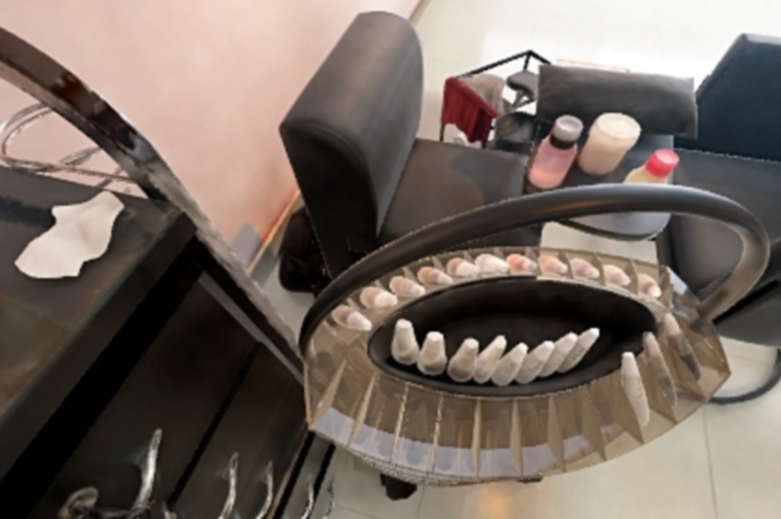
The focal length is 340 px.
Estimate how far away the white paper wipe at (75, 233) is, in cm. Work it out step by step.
Actual span ≈ 7.3 cm
Opposite edges: (44, 277), (107, 191)
Apparent span = √((107 − 44)² + (277 − 191)²) = 107 px
Distance = focal length × actual span ÷ apparent span = 340 × 7.3 ÷ 107 = 23.2 cm
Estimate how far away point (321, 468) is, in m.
0.728
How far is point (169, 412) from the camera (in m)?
0.312
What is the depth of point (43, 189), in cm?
26.5
